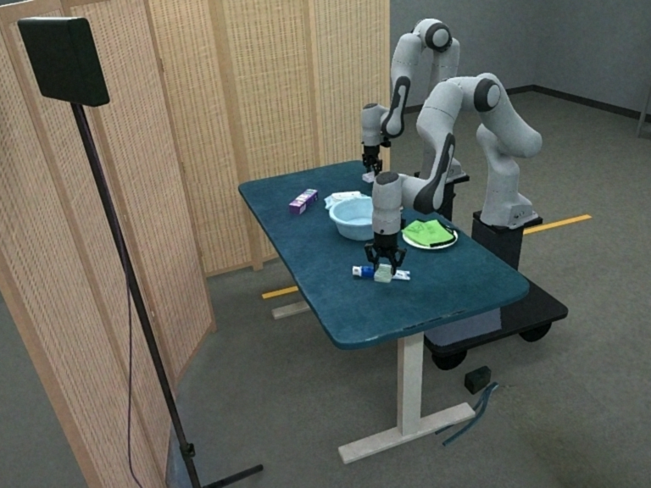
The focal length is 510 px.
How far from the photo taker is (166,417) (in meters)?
2.107

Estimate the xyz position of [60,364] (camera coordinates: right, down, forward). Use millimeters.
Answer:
(-552, 252, 1039)

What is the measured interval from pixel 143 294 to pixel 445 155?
128.3 cm

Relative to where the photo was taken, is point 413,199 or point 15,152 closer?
point 15,152

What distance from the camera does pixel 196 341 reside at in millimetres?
2531

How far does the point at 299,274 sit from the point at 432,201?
1.875ft

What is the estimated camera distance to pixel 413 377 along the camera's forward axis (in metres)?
1.912

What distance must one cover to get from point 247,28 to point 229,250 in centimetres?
128.4

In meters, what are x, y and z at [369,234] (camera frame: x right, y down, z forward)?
(0.170, -0.038, 1.985)

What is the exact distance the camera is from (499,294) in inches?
64.87

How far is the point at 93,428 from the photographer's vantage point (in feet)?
3.910

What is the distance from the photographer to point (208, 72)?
8.591 feet

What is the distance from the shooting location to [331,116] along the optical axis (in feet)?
10.107

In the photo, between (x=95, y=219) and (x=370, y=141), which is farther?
(x=370, y=141)

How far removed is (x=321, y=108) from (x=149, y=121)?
49.53 inches

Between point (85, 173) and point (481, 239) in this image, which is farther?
point (481, 239)

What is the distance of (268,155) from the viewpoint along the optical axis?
9.775 ft

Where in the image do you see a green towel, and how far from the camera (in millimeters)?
[431,235], 1967 millimeters
